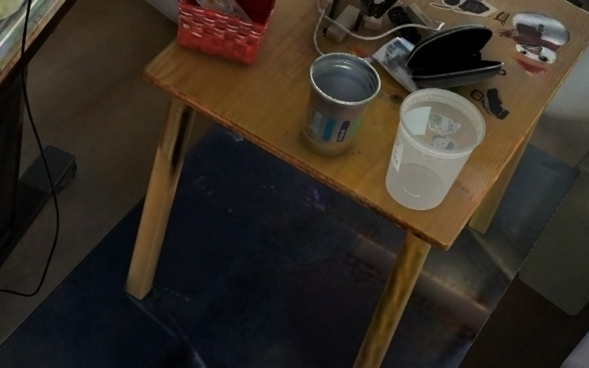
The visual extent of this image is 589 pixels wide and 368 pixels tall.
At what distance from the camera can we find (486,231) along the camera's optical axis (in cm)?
264.9

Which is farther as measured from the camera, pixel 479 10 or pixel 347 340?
pixel 347 340

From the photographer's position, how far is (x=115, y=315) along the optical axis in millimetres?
2350

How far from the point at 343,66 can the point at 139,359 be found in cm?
67.6

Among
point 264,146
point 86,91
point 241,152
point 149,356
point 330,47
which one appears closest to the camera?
point 264,146

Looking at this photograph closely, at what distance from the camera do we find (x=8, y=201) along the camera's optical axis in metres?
2.727

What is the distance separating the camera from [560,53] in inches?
86.57

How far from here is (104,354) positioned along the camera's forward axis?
2295 millimetres

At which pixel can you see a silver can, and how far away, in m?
[331,124], 1.893 m

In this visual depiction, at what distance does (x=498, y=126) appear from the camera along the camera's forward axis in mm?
2059

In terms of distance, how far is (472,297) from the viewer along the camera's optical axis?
2.535m

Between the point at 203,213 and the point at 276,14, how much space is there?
0.537 m

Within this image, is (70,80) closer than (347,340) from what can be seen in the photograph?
No

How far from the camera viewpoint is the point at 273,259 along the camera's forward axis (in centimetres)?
249.9

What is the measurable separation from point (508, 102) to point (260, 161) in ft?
2.228

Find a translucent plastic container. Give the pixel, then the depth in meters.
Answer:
(426,159), 1.827 meters

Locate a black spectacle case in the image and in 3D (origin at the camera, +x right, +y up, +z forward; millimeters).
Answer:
[447,63], at (228, 180, 2065)

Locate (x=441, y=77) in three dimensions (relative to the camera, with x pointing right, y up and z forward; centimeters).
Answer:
(21.4, 15.6, 201.9)

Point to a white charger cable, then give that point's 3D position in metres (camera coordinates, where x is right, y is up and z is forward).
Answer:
[355, 35], at (0.092, 0.223, 2.088)

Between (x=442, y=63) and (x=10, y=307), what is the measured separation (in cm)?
116.6

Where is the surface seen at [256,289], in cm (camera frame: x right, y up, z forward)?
(-6.7, -18.6, 244.7)
